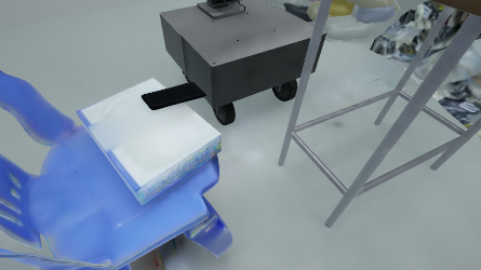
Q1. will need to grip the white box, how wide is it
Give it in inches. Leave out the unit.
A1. 8.2

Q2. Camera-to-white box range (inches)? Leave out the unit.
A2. 20.7

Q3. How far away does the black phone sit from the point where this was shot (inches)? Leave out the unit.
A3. 23.3

